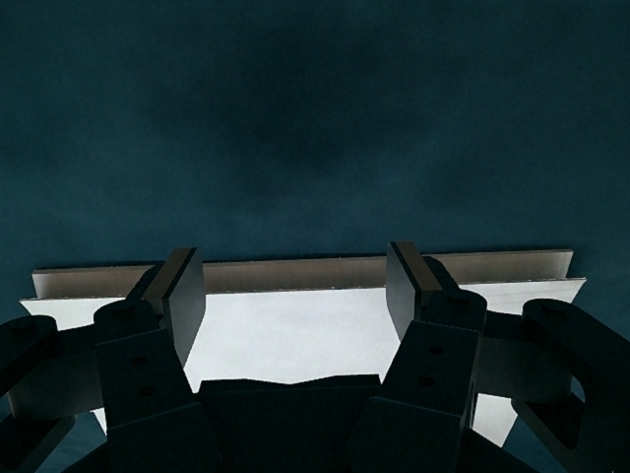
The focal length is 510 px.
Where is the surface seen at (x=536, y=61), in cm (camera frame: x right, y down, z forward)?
(6.4, -5.0, 14.6)

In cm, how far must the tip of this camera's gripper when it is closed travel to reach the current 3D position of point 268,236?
4.0

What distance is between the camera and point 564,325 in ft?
0.327

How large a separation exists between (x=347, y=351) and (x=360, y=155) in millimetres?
95

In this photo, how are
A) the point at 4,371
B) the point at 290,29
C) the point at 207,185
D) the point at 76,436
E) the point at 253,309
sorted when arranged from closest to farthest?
the point at 4,371 → the point at 290,29 → the point at 207,185 → the point at 253,309 → the point at 76,436

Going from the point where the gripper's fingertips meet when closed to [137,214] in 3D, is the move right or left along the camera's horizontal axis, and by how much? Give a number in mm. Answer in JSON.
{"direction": "left", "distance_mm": 57}

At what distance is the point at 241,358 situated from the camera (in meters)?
0.222

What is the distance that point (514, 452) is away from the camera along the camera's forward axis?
0.342m

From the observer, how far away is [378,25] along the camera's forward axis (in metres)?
0.137

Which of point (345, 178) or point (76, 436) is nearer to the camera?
point (345, 178)

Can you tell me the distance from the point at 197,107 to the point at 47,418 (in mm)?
91

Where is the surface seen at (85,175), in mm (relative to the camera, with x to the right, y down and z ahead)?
(-76, -20, 167)

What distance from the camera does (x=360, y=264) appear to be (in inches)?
7.83

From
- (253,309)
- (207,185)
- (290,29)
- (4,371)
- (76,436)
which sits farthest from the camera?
(76,436)

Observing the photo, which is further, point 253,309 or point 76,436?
point 76,436

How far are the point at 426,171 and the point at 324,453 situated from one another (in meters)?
0.120

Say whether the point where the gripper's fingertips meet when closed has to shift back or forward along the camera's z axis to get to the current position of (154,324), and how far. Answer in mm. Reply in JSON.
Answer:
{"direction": "back", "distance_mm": 50}

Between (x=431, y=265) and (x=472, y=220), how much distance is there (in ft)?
0.182

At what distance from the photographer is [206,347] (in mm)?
215

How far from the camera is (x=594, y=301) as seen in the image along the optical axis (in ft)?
0.745

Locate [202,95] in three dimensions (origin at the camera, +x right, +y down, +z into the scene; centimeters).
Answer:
(-3.3, -4.1, 14.9)

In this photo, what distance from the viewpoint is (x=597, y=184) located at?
0.589ft

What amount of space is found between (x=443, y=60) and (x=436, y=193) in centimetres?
5.0

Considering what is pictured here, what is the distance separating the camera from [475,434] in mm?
74

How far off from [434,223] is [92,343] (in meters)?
0.126

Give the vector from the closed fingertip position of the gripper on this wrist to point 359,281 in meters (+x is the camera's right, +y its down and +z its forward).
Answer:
(0.024, 0.005, 0.049)

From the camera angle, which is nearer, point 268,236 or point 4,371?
point 4,371
